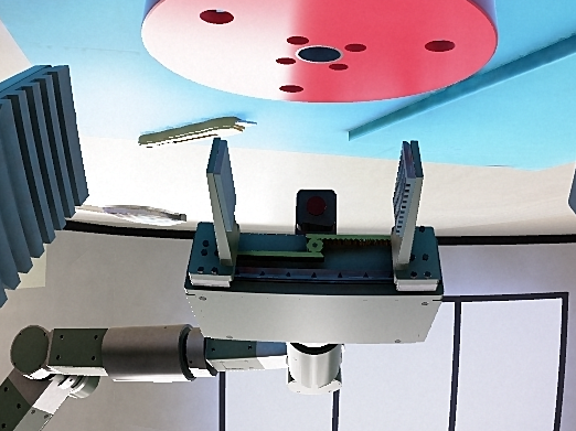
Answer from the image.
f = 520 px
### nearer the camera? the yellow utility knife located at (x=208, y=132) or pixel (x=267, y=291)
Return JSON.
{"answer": "pixel (x=267, y=291)"}

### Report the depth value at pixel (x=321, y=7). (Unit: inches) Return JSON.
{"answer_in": 5.1}

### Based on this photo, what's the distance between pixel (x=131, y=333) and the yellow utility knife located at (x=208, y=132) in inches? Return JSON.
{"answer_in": 9.4}

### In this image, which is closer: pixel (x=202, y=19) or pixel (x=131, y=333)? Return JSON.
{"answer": "pixel (x=202, y=19)"}

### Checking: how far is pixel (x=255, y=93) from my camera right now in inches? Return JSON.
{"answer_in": 8.2}

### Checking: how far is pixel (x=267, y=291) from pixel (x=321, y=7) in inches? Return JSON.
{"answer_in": 7.9}

